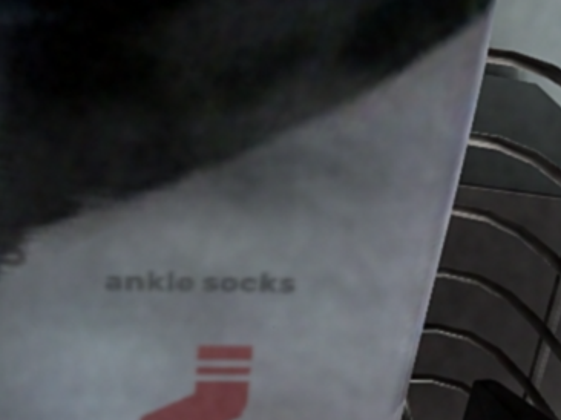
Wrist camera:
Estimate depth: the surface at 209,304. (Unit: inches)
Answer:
5.5
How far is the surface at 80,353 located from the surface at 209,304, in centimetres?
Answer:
2.6
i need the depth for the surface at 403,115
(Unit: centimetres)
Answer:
12.5
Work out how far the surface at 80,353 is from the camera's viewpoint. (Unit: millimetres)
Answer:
141
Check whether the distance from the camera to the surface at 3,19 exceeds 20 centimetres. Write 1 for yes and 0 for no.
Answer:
0
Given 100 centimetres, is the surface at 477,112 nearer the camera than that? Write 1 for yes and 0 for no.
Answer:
1
